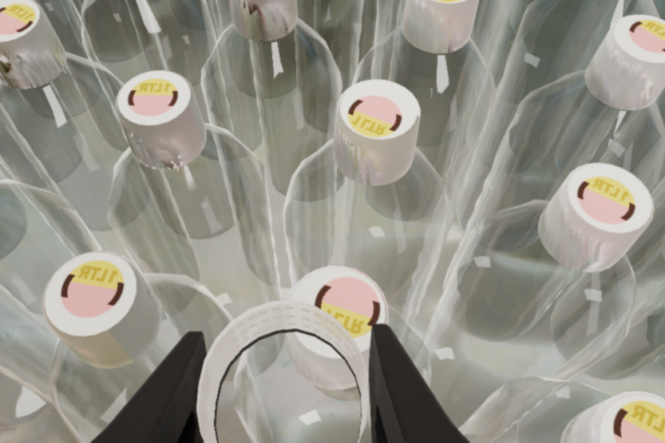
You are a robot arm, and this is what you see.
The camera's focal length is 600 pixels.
The left-right offset of pixel column 636, row 394 with respect to the end effector is 9 cm right.
The separation between the fingertips and pixel column 108, row 356 measures 8 cm.
